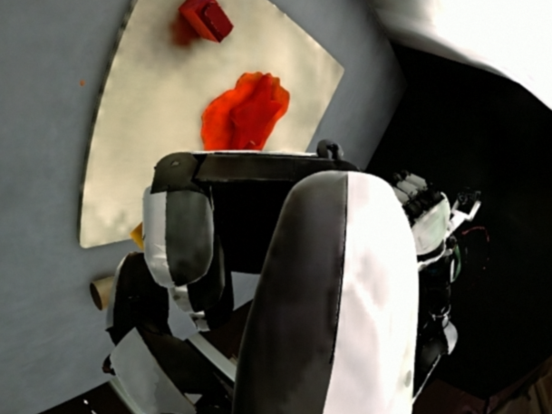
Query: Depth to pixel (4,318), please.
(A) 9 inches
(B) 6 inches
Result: (B)
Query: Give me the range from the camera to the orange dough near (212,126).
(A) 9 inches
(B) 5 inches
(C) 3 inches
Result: (A)
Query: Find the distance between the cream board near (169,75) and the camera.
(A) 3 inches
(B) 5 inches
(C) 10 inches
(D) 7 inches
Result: (D)
